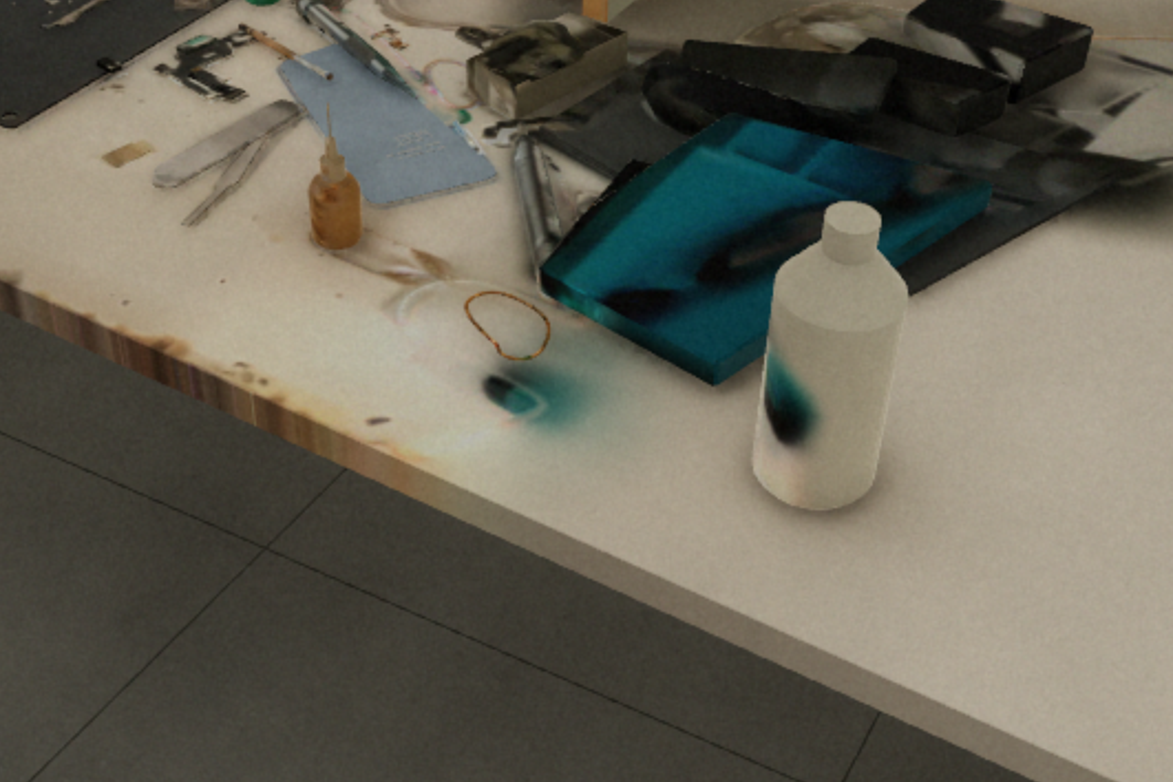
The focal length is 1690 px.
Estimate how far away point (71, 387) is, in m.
1.76
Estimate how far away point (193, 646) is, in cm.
152.2
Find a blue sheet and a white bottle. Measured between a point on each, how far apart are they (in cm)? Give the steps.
Blue sheet: at (403, 127), depth ≈ 90.0 cm
White bottle: at (816, 356), depth ≈ 66.4 cm
Offset across the image ≈ 25.4 cm
Depth offset = 90.0 - 66.4 = 23.6 cm
Total distance = sqrt(offset across the image^2 + depth offset^2) = sqrt(25.4^2 + 23.6^2) = 34.7 cm
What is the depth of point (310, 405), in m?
0.73
